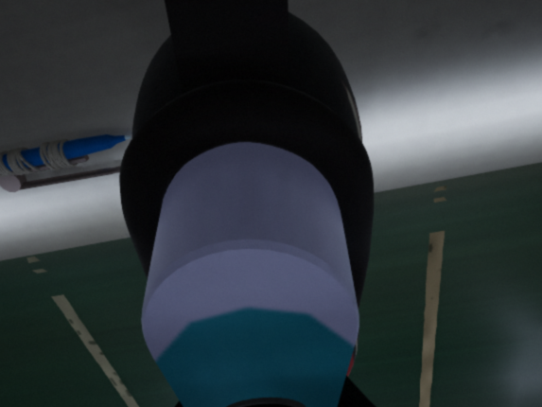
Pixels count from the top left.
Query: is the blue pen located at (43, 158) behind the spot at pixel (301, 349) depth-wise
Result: Yes.
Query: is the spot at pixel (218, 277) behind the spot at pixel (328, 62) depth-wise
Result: No.
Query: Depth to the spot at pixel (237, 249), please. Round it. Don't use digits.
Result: One inch.
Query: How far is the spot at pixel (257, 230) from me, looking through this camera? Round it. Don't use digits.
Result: One inch.
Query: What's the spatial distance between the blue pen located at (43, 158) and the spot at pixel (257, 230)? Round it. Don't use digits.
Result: Eight inches.
